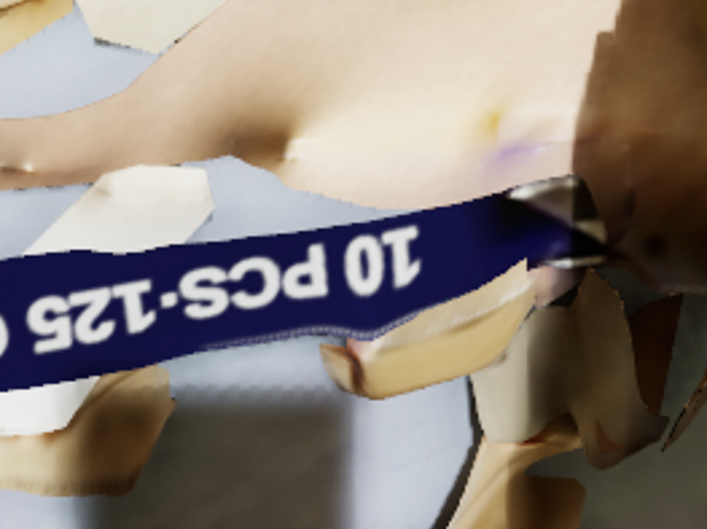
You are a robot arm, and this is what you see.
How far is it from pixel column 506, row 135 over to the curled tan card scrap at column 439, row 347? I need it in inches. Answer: About 1.3 in
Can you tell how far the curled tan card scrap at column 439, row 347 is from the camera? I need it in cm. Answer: About 22.3 cm
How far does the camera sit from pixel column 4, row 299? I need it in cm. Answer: About 20.1 cm
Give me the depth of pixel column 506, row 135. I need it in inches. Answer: About 8.7 in
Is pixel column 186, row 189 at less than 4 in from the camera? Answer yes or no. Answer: No
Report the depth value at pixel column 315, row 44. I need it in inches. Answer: About 8.1 in
